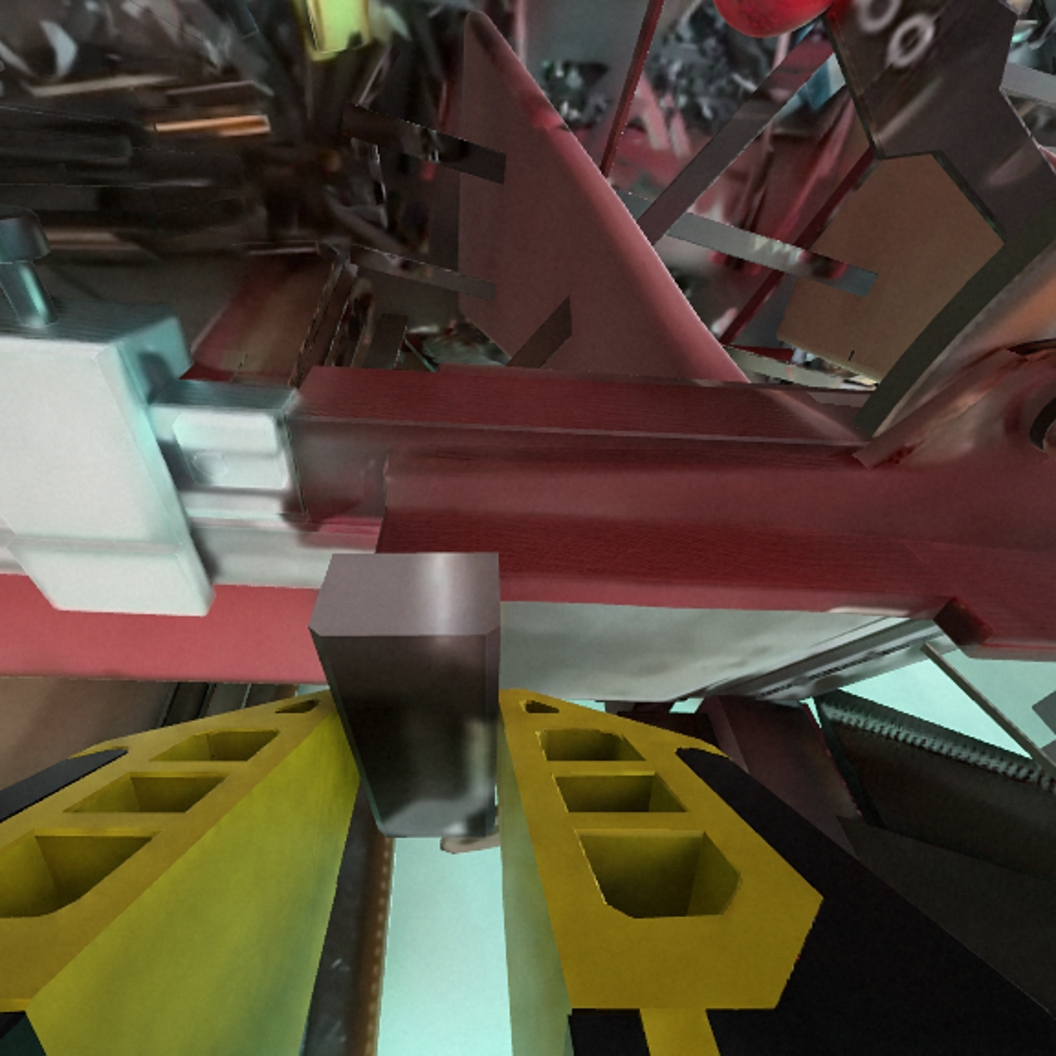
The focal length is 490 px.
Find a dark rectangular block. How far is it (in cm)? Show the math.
Position in the image: (400, 615)
Edge pixels: (332, 694), (498, 694)
Size in the image = 498 - 332 = 166 px
Real size ≈ 2.3 cm
Distance = focal length × real size / size in the image = 490 × 2.3 / 166 = 6.8 cm
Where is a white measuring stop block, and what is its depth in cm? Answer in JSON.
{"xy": [21, 367], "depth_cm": 11.5}
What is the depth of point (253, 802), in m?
0.050
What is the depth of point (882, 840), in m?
0.200
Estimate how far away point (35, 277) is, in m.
0.119
